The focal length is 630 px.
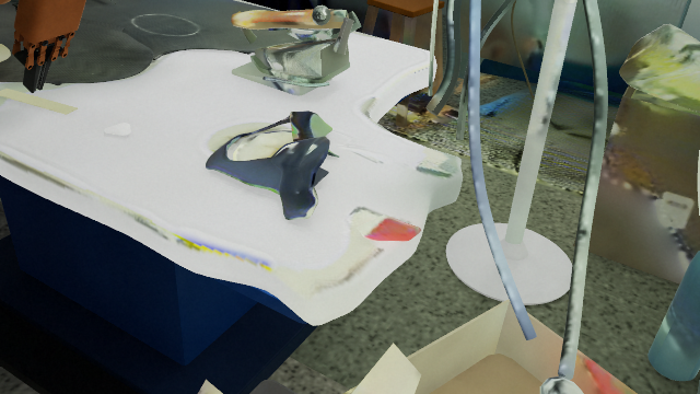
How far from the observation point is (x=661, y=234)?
1866 millimetres

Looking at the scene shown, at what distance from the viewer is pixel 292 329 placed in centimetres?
156.6

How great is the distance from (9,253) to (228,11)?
0.926 meters

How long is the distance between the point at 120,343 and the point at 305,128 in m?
0.866

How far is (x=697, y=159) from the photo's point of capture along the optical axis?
172.1cm

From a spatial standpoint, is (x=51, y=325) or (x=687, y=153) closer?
(x=51, y=325)

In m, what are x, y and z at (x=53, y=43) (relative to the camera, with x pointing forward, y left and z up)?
(0.912, 0.430, 0.223)

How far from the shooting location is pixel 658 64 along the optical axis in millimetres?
1891

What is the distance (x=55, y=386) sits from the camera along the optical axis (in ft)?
4.564

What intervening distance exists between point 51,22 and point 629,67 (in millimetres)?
1652

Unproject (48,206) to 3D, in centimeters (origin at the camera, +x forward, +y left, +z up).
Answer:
(145.0, 69.4, -2.1)

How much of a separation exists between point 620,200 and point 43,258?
1.617 meters

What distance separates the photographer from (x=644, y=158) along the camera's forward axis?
1791 mm

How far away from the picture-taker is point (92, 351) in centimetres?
146.3

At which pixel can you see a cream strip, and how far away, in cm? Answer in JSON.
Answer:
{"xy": [22, 97], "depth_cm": 100.4}

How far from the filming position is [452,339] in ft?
2.740

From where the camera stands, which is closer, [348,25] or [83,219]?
[348,25]

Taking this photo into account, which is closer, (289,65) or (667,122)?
(289,65)
